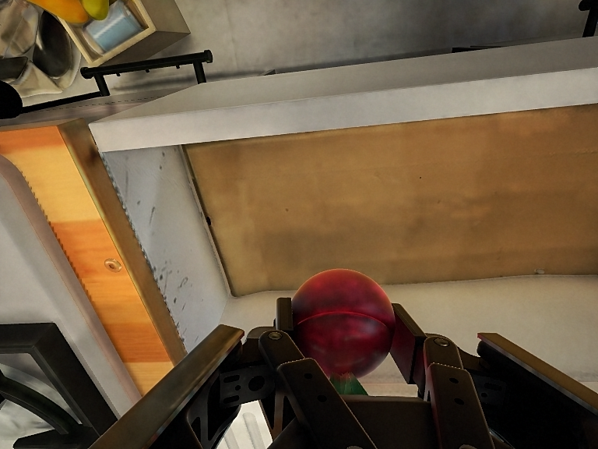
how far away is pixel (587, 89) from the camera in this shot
107 mm
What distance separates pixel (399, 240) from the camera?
236 mm
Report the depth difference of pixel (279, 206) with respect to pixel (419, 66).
56 mm
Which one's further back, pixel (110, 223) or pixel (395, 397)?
pixel (110, 223)
